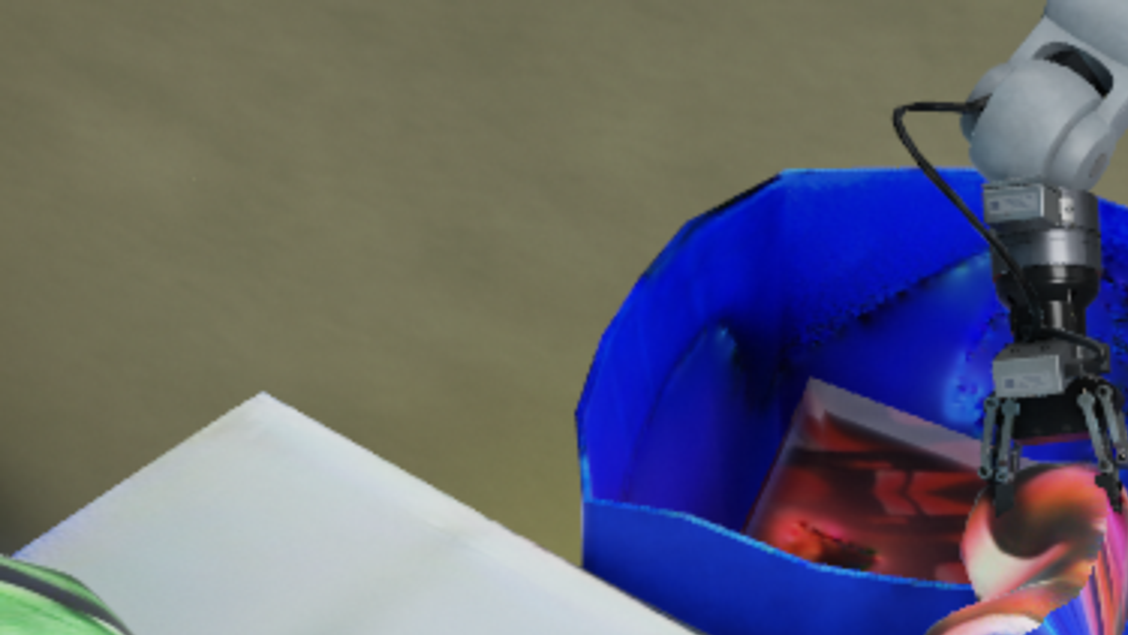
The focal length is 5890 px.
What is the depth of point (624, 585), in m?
4.153
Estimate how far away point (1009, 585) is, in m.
3.890
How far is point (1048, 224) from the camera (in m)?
3.900
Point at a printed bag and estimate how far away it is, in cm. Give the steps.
Location: (1024, 564)
Edges: (959, 553), (1127, 615)
Span in the image = √((1127 − 959)² + (615 − 553)²) = 179 px
Physical span ≈ 12.3 cm
Depth = focal length × physical span ÷ span in the image = 5890 × 12.3 ÷ 179 = 404.7 cm
